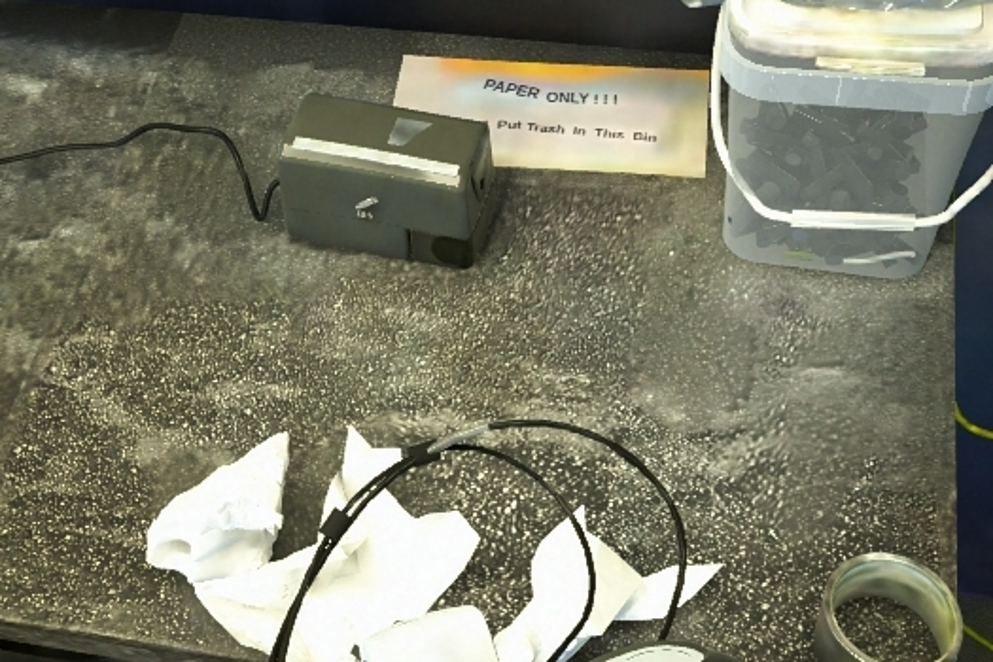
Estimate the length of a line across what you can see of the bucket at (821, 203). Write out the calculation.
Actual size ≈ 18.0 cm
Opposite edges: (711, 117), (968, 148)
Size in pixels = √((968 − 711)² + (148 − 117)²) = 259 px
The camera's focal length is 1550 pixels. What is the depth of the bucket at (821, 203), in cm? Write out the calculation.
Depth = focal length × actual size / size in pixels = 1550 × 18.0 / 259 = 107.7 cm
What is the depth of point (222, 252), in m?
1.261
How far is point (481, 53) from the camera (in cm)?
138.1
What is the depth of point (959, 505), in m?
1.814
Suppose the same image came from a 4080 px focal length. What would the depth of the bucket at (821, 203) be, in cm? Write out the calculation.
Depth = focal length × actual size / size in pixels = 4080 × 18.0 / 259 = 283.6 cm
